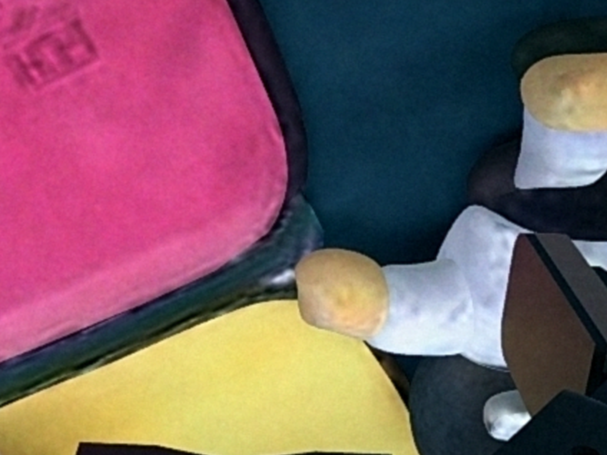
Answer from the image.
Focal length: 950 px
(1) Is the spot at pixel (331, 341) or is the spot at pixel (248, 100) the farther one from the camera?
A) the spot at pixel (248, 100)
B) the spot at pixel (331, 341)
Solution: B
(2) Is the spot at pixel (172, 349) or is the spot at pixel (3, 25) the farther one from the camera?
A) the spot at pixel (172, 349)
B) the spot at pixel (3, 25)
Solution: A
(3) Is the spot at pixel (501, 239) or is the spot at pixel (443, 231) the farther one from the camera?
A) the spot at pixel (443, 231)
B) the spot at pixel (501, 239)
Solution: A
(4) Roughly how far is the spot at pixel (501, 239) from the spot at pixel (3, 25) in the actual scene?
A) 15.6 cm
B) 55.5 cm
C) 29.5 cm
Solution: A
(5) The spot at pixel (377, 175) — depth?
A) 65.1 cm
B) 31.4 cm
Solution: B
